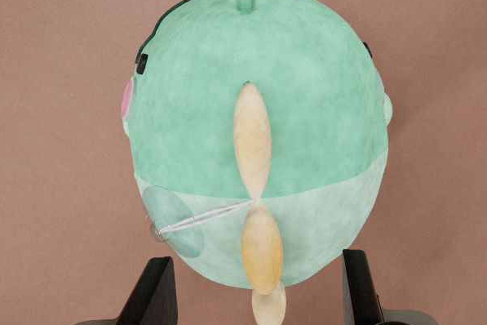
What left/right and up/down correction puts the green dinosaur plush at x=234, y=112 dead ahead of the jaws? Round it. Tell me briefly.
Go 1 centimeter left and 4 centimeters up.
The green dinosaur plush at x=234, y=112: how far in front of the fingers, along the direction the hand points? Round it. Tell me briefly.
Around 3 centimeters to go.
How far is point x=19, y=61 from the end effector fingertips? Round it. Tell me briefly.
approx 27 centimeters
